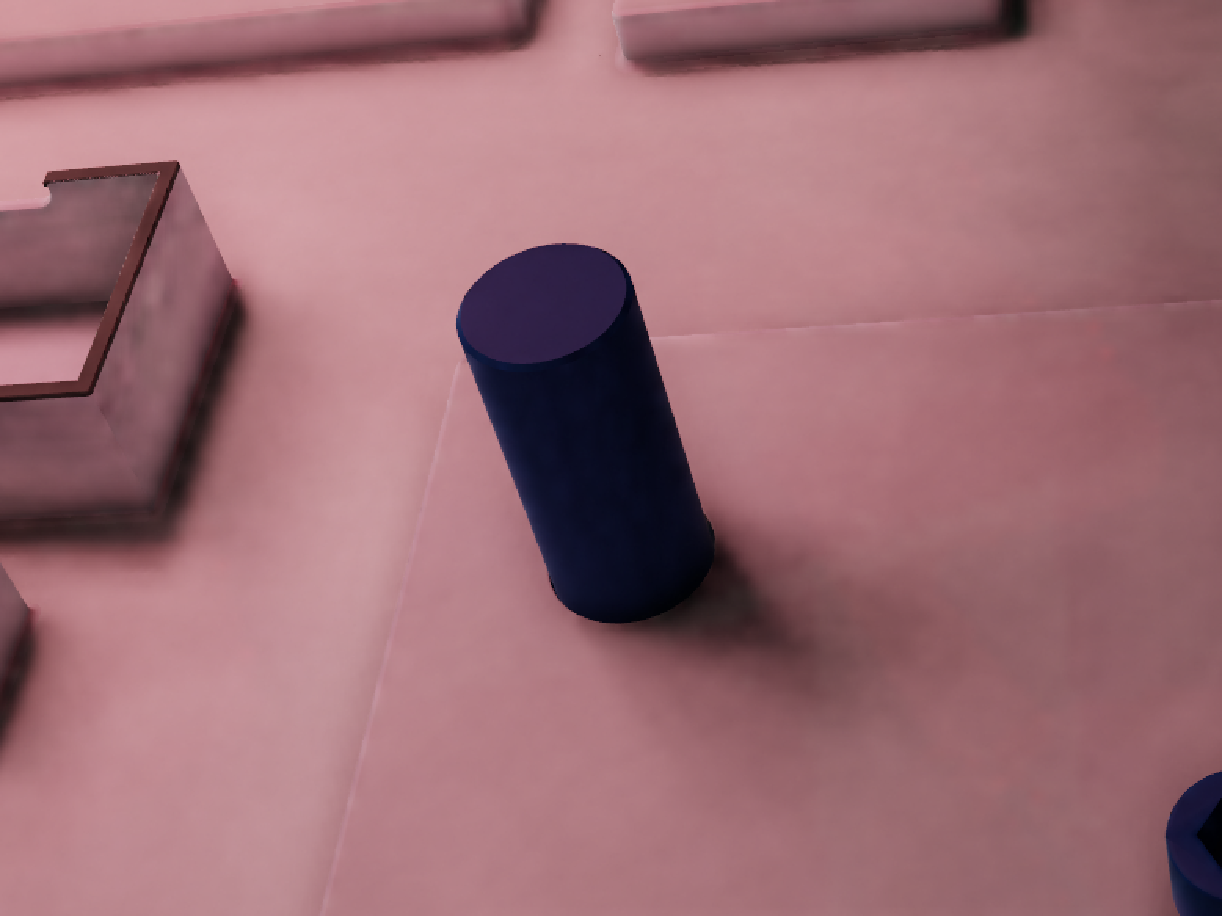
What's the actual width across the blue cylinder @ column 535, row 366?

0.016 m

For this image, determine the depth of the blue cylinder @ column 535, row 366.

0.216 m

